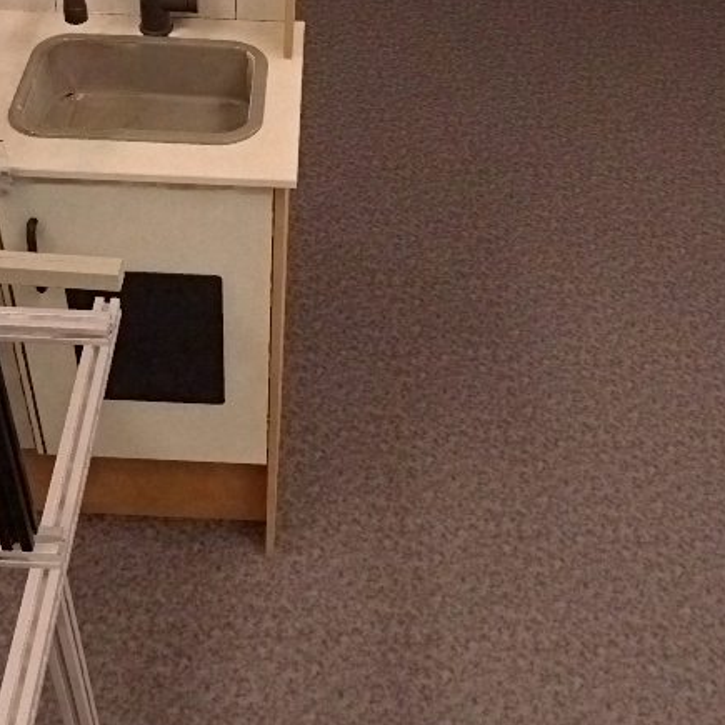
[INFO] depth at the surface at (515, 70) (meters): 2.26
[INFO] depth to the surface at (235, 87) (meters): 1.10
[INFO] the surface at (675, 717) camera distance (meters): 1.32
[INFO] sensor-to-surface at (105, 427) distance (meters): 1.21
[INFO] farther from viewpoint the surface at (119, 599) vs the surface at (724, 320): surface at (724, 320)
[INFO] depth to the surface at (585, 425) (meters): 1.61
[INFO] 3D dist the surface at (235, 87) to the surface at (724, 320) (meters): 1.02
